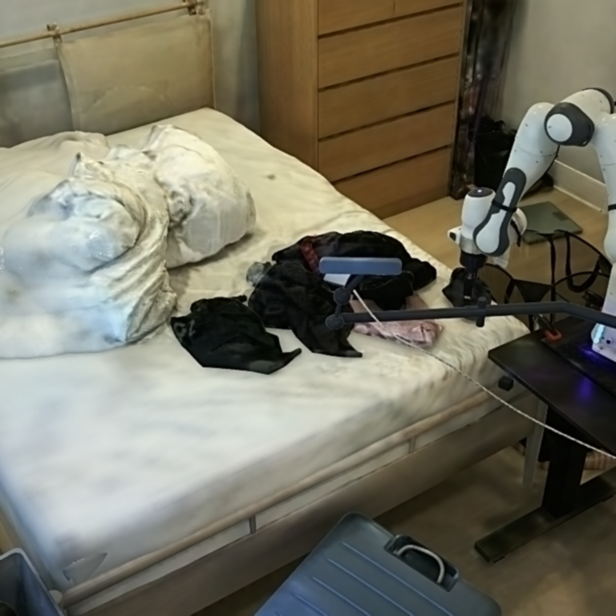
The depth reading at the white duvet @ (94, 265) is 2.80 meters.
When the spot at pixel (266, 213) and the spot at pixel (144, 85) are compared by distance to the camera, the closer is the spot at pixel (266, 213).
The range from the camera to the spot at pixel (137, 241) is 2.90 meters.
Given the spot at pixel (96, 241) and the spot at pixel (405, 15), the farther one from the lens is the spot at pixel (405, 15).
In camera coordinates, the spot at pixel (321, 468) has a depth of 2.55 meters.
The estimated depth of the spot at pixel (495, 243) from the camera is 2.56 meters.
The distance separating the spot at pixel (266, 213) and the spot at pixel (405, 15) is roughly 1.37 meters.
